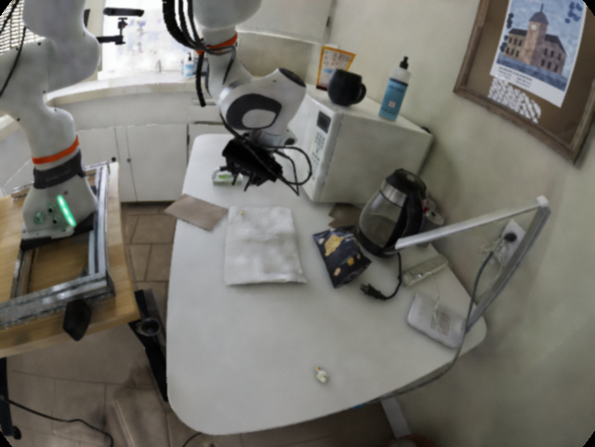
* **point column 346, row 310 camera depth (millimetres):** 517
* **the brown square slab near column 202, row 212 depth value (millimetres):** 669
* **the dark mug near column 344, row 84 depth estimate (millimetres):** 647
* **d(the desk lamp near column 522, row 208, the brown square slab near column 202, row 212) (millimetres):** 751
